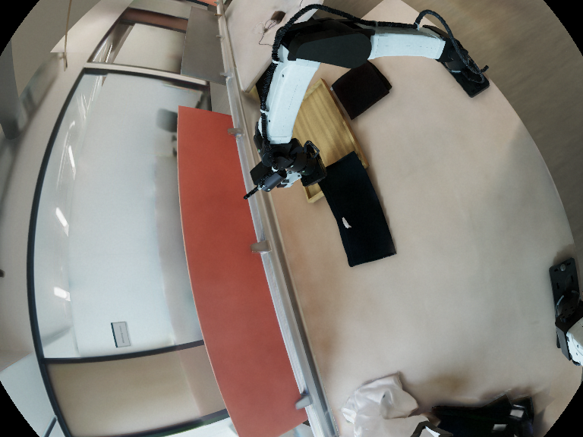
The vector from the folded black towel @ (x=364, y=86) to the wooden tray wall @ (x=350, y=131) has a length of 15.5 centimetres.
In terms of distance to the camera, between the folded black towel @ (x=364, y=86) and the surface at (x=478, y=146) the larger belongs to the folded black towel @ (x=364, y=86).
The wooden tray wall @ (x=350, y=131) is at a depth of 64.5 centimetres.
From where the picture was taken, the surface at (x=222, y=300) is about 74.2 centimetres away.
